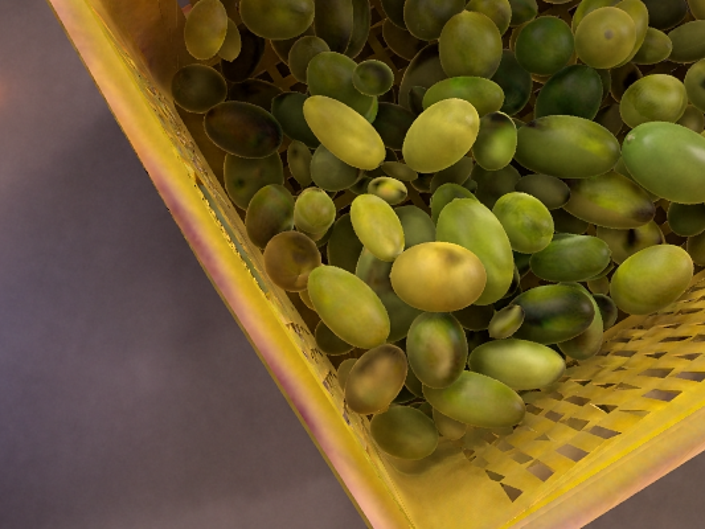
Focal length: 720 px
Question: Which is further off, pixel (225, 70) or the green fruit located at (693, 176)?
Answer: pixel (225, 70)

Question: Tell me: pixel (364, 331) or pixel (617, 499), which is nearer the camera?
Answer: pixel (617, 499)

Question: Depth estimate for the middling yellow-green fruit located at (640, 284), please. In mm, please.
Answer: 463

Question: Pixel (285, 245) is less than 200mm from camera, true? Reply YES or NO.
Answer: NO

